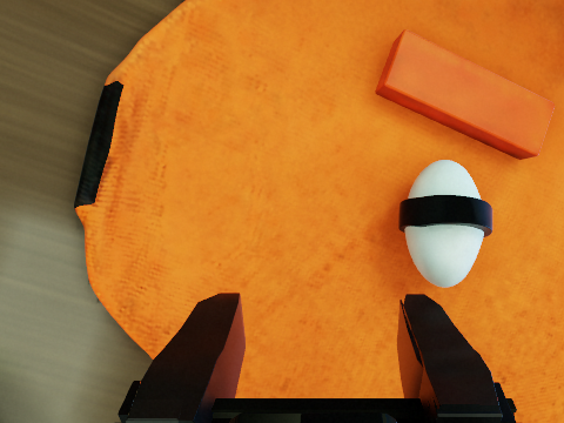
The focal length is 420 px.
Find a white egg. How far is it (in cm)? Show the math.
Location: (447, 195)
Endpoints: (416, 266), (472, 179)
Apparent span = √((472 - 416)² + (266 - 179)²) = 103 px
Physical span ≈ 4.5 cm
Depth = focal length · physical span / apparent span = 420 · 4.5 / 103 = 18.3 cm
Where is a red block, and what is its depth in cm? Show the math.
Location: (436, 95)
Endpoints: (386, 59), (546, 132)
Apparent span = √((546 - 386)² + (132 - 59)²) = 176 px
Physical span ≈ 8.8 cm
Depth = focal length · physical span / apparent span = 420 · 8.8 / 176 = 21.0 cm
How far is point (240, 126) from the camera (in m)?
0.19
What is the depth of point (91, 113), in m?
0.18
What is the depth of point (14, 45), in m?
0.18
